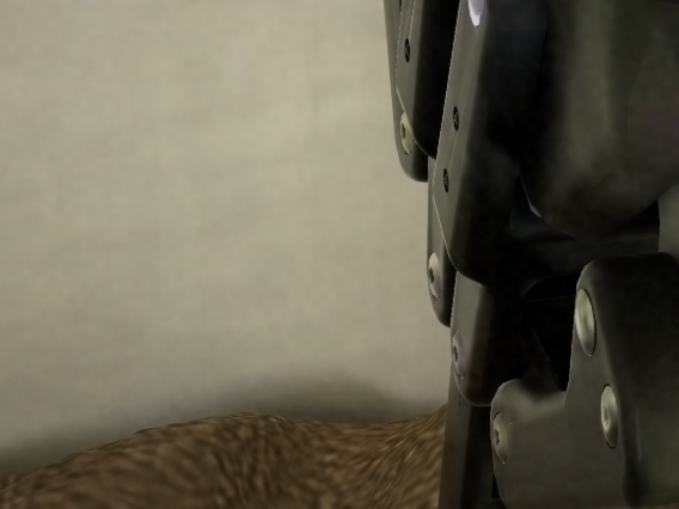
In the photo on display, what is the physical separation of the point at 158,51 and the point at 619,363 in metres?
0.156

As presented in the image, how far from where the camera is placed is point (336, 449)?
1.423 ft

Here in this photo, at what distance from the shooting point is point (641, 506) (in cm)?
28.3

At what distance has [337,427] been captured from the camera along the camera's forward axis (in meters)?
0.442

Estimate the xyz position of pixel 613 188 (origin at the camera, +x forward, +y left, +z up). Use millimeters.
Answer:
(293, -25, 6)

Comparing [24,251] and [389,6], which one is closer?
[389,6]

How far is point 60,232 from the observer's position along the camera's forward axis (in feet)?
1.437

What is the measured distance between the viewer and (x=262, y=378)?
45.5 centimetres

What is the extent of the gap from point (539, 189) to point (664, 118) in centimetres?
3.5

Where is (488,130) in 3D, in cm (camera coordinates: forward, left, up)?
(31.0, -1.5, 1.2)

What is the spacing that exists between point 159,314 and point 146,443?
0.125 ft

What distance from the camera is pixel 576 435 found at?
0.298 m

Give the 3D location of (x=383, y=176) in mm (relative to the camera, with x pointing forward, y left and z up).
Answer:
(440, -6, 11)

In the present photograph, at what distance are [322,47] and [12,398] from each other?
6.9cm

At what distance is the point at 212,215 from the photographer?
44.0 centimetres

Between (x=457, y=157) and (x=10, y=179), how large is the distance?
12.8 centimetres

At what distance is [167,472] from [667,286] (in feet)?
0.444

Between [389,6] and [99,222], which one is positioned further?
[99,222]

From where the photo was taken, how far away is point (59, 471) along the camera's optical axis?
409 mm

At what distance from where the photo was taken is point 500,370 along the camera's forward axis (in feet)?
1.121
